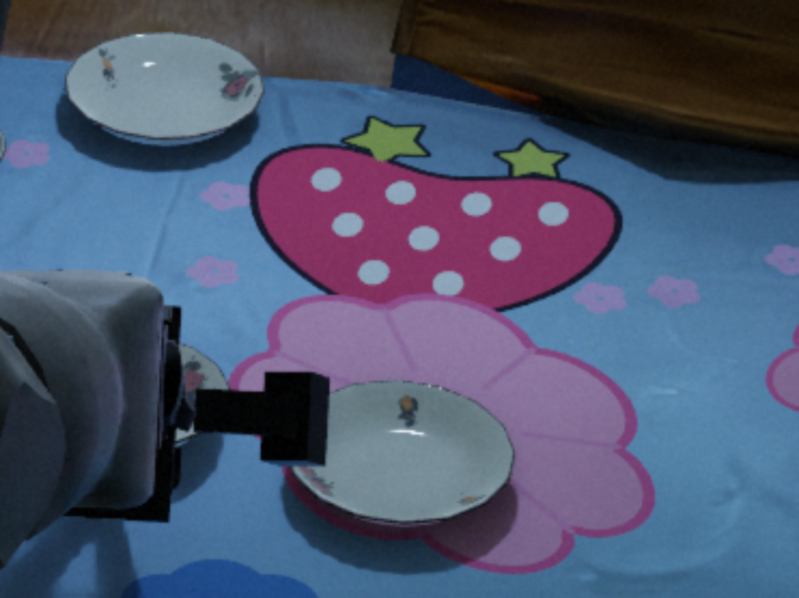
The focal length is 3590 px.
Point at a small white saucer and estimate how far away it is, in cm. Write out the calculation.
Position in the image: (173, 82)
Edge pixels: (65, 89), (264, 89)
Size in the image = 264 − 65 = 199 px
Actual size ≈ 11.5 cm
Distance = focal length × actual size / size in the image = 3590 × 11.5 / 199 = 207.5 cm
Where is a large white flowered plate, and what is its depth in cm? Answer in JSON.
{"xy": [425, 461], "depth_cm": 181.8}
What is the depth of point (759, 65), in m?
2.09
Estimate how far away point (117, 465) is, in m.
1.41
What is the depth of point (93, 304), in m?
1.41
